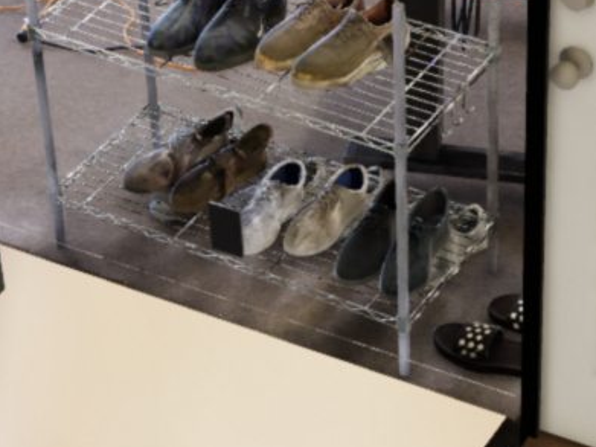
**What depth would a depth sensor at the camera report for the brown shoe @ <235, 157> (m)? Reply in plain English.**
From the viewpoint of this photo, the brown shoe @ <235, 157> is 5.1 metres away.

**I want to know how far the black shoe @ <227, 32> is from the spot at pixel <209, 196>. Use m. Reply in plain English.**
Measured point to point, the black shoe @ <227, 32> and the spot at pixel <209, 196> are 0.5 metres apart.

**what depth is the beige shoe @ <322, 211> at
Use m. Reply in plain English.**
From the viewpoint of this photo, the beige shoe @ <322, 211> is 4.9 metres away.

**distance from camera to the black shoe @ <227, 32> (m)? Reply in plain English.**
The depth of the black shoe @ <227, 32> is 4.7 metres.

